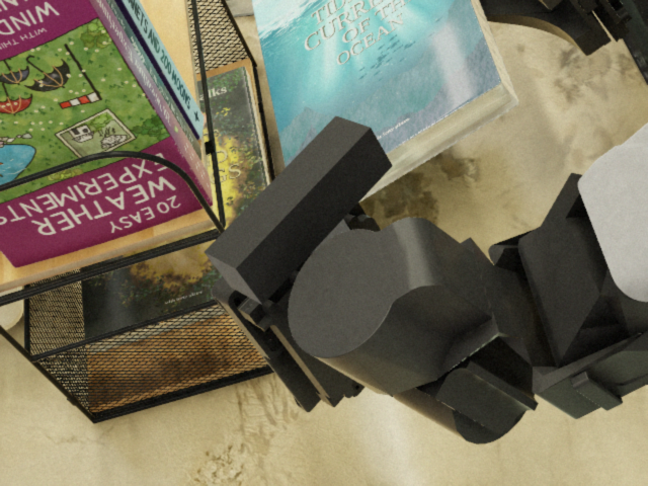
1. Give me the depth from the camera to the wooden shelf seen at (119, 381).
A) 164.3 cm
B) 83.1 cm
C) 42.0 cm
B)
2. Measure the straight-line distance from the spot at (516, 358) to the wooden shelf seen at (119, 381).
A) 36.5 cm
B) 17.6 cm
A)
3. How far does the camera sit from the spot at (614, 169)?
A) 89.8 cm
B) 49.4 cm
B)
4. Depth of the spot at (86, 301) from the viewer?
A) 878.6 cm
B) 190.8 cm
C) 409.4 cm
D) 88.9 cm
D)
